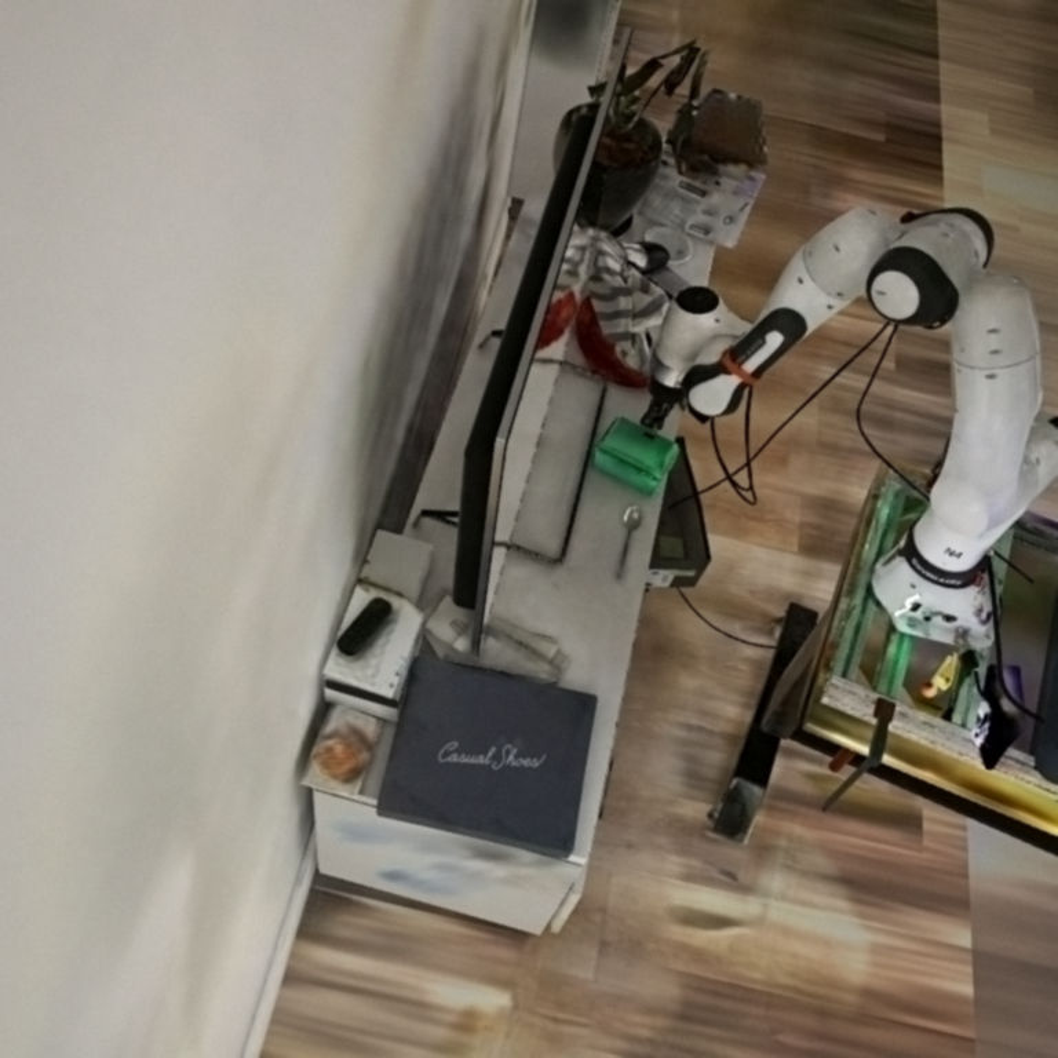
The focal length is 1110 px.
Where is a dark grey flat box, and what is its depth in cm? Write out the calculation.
Position in the image: (462, 721)
Edges: (393, 735), (583, 777)
Span in pixels = √((583 - 393)² + (777 - 735)²) = 195 px
Physical span ≈ 30.8 cm
Distance = focal length · physical span / span in pixels = 1110 · 30.8 / 195 = 175.3 cm
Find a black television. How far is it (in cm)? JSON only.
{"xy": [565, 269], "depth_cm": 166.4}
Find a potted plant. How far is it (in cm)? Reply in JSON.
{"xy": [627, 146], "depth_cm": 233.5}
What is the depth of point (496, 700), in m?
1.801
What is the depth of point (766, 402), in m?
3.119
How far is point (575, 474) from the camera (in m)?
2.127
